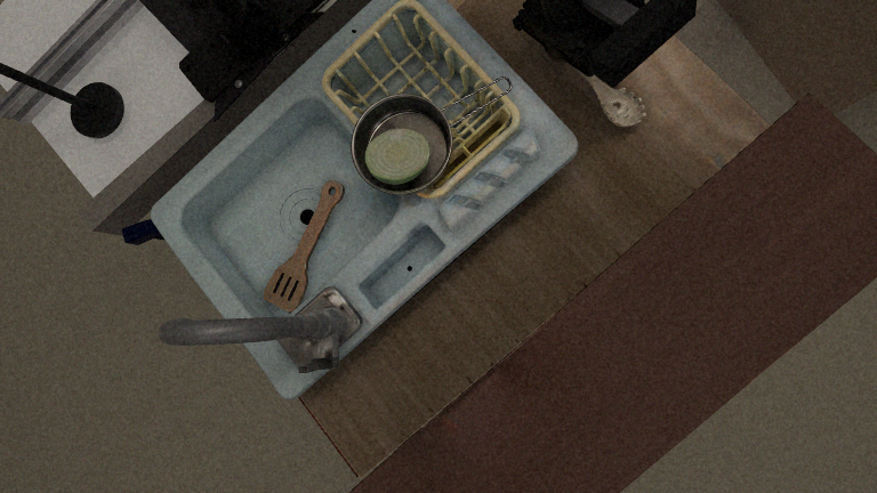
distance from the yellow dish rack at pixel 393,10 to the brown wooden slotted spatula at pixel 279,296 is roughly 13.1 inches
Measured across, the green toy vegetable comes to 2.4 inches.
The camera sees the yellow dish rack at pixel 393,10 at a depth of 22.7 inches.
